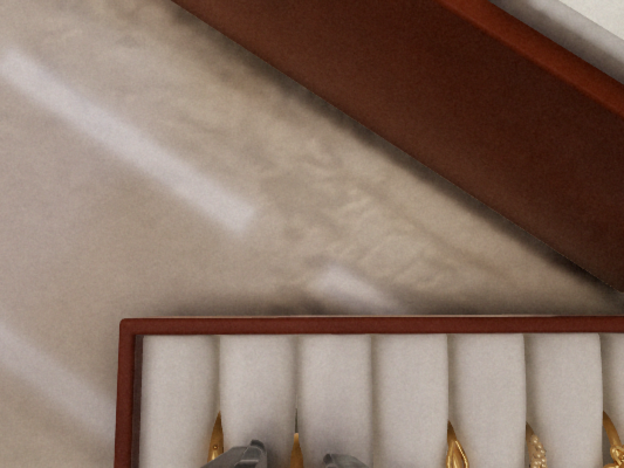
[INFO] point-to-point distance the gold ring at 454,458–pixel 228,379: 4 cm
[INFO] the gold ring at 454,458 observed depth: 10 cm
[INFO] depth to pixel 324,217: 13 cm
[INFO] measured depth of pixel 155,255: 13 cm
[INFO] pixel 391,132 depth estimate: 13 cm
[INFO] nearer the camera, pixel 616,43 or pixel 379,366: Pixel 616,43
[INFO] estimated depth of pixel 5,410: 12 cm
